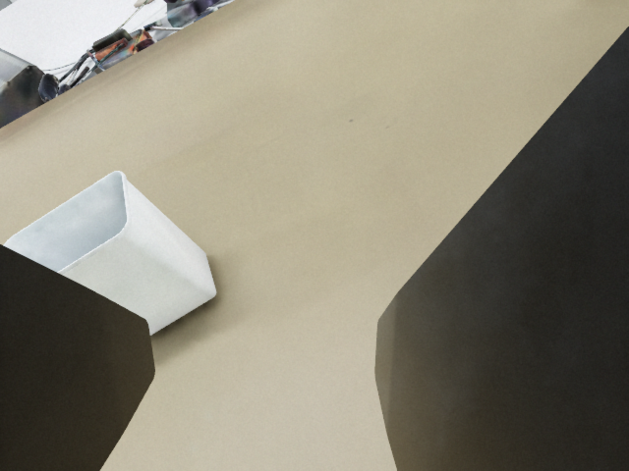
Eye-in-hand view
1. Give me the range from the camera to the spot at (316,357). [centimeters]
About 24.4cm.
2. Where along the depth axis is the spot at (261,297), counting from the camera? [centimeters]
About 28.2cm.
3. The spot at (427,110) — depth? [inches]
About 12.5in.
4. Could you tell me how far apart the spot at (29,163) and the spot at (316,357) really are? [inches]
About 19.1in.
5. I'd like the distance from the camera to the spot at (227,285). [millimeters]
About 300mm.
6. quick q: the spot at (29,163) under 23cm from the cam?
No.
